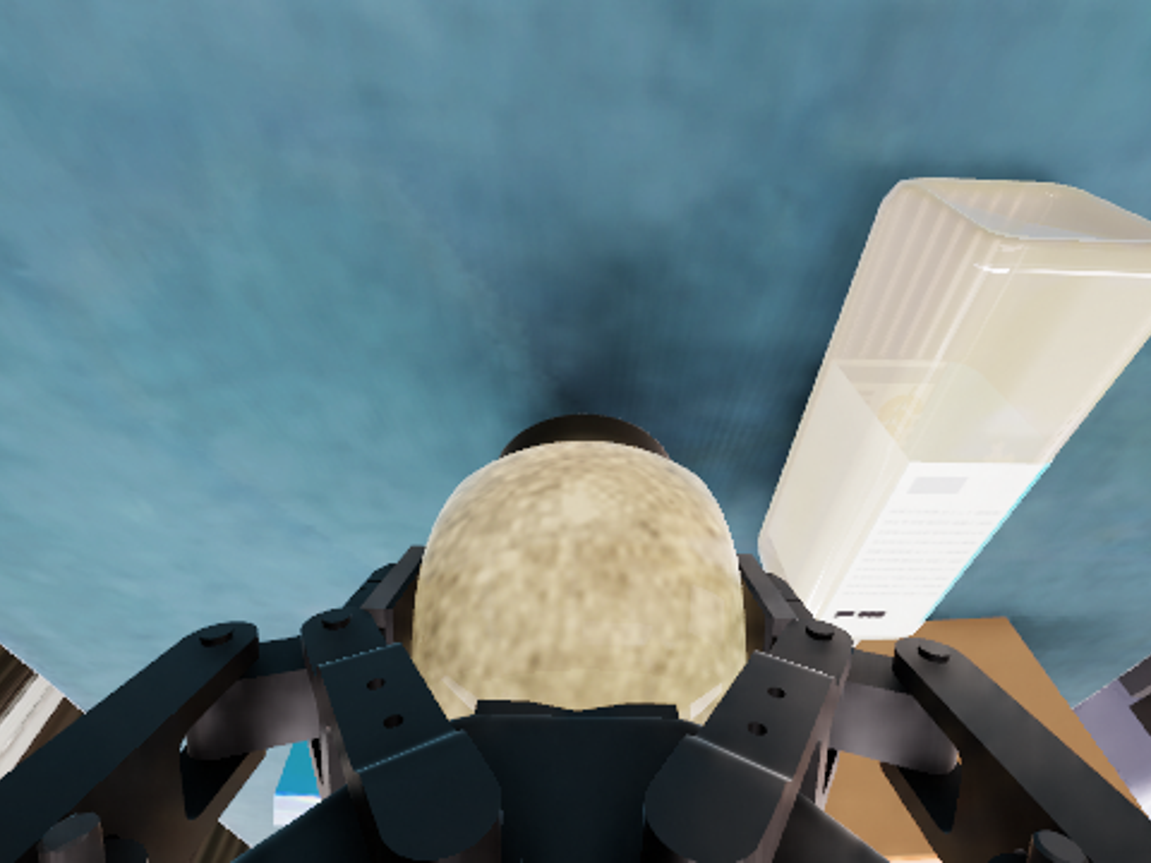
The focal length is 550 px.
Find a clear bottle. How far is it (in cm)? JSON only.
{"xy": [991, 322], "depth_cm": 13.0}
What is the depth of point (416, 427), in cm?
21.8
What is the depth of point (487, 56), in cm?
14.0
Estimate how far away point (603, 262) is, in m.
0.18
